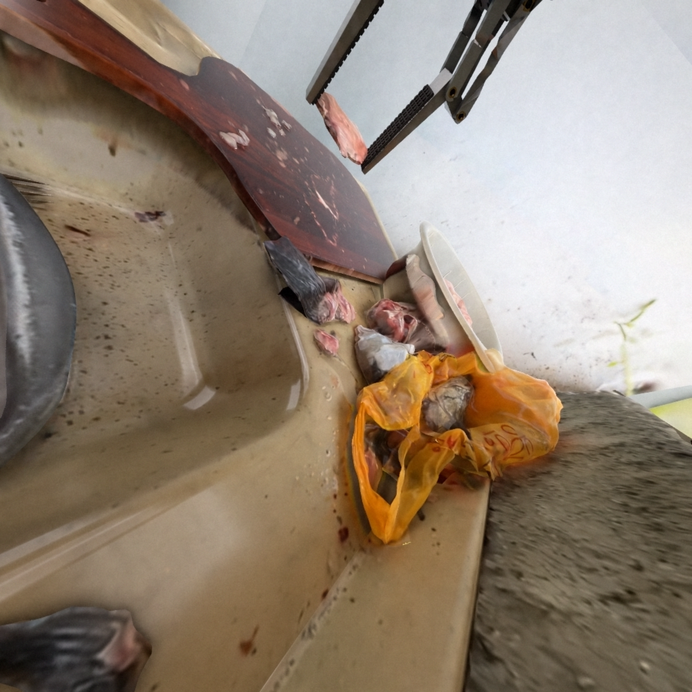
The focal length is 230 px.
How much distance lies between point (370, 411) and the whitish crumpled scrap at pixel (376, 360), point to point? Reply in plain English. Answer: About 2.4 in apart.
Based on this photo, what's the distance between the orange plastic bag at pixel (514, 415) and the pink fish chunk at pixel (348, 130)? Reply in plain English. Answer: My estimate is 13.4 in.
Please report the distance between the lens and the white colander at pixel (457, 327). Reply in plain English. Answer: Around 12.1 in.
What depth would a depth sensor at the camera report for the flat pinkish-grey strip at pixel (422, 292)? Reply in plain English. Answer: It's 12.5 in away.
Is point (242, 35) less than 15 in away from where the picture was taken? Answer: nope
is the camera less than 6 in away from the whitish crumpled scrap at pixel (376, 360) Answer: nope
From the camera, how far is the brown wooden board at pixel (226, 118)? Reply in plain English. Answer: That's 9.0 in.
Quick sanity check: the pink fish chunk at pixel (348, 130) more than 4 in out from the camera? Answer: yep
